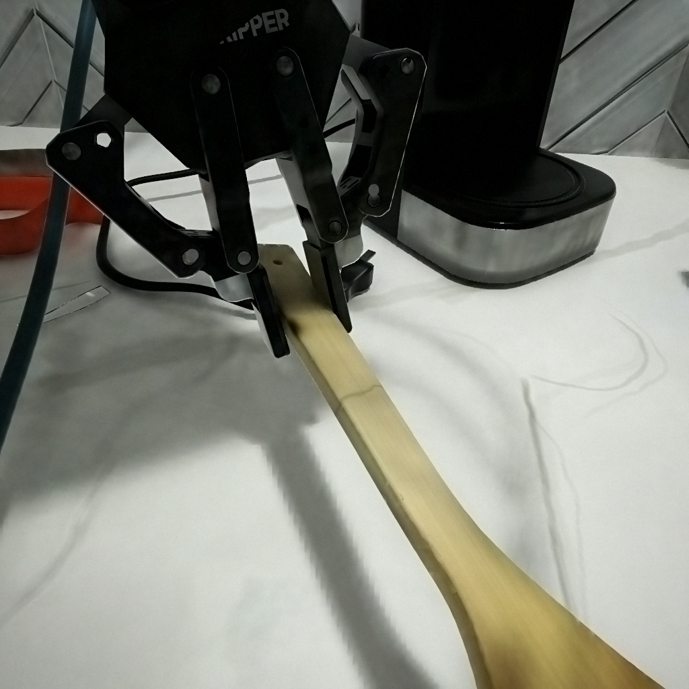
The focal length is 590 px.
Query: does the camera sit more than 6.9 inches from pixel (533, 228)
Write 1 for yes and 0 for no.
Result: 1
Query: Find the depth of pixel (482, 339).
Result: approximately 13.5 inches
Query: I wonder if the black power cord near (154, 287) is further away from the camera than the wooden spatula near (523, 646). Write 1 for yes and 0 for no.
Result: 1
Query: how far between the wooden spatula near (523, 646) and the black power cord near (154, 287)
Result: approximately 11.7 inches
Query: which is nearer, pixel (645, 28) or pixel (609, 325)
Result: pixel (609, 325)
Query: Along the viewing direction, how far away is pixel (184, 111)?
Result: approximately 7.4 inches
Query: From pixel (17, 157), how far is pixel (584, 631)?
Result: approximately 19.1 inches
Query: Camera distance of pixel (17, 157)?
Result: approximately 17.7 inches
